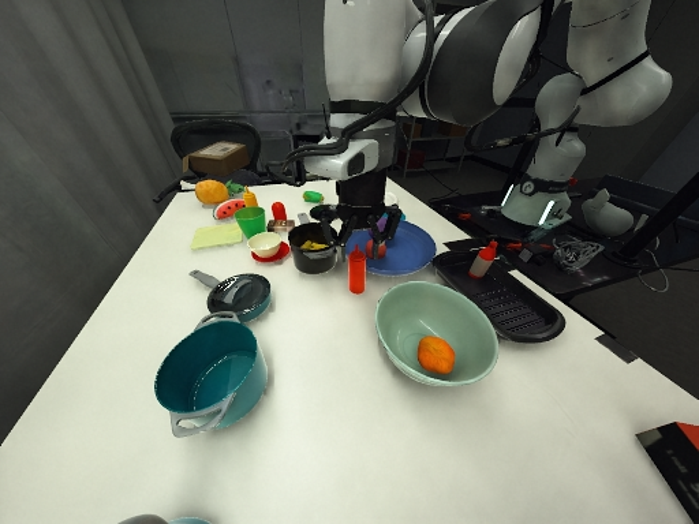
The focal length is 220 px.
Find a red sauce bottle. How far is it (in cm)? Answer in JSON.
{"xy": [489, 251], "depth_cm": 46.3}
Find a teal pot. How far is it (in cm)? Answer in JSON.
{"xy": [186, 380], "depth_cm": 30.2}
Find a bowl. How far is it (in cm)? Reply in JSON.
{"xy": [402, 326], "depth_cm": 38.5}
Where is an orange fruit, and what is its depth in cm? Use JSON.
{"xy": [432, 347], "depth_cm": 31.6}
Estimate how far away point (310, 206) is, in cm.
79.3
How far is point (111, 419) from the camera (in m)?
0.287
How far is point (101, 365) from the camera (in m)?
0.341
